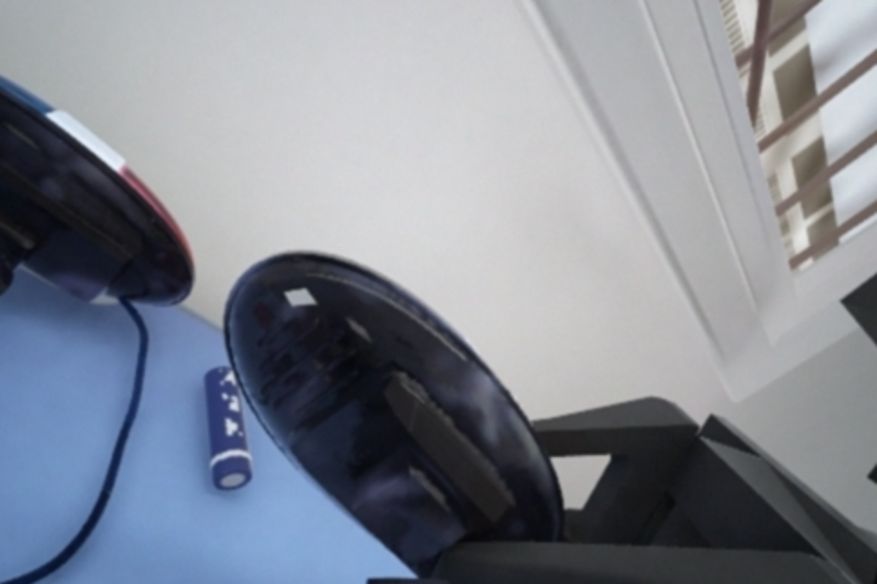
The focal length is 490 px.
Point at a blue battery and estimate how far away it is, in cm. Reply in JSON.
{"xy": [218, 389], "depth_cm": 19.3}
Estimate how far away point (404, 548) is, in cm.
9.6
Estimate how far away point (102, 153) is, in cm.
15.6
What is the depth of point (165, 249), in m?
0.168
